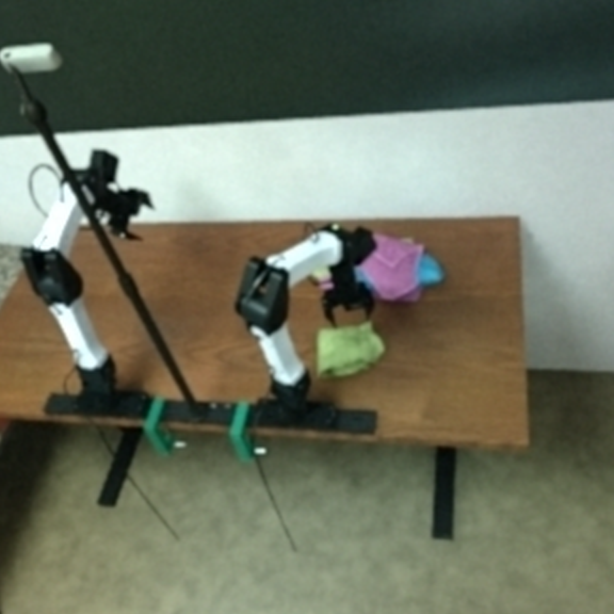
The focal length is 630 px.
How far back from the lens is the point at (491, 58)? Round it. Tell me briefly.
Roughly 1.6 m.

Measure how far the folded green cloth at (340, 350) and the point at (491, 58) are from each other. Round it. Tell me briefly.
About 0.8 m.

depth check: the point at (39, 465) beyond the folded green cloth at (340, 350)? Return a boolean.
true

